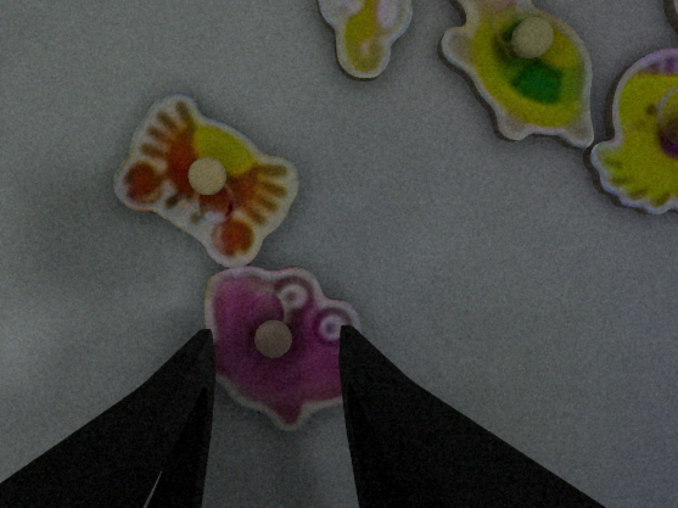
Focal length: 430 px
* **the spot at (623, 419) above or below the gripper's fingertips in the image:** below
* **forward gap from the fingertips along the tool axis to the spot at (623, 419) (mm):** 16
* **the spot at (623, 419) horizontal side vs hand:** right
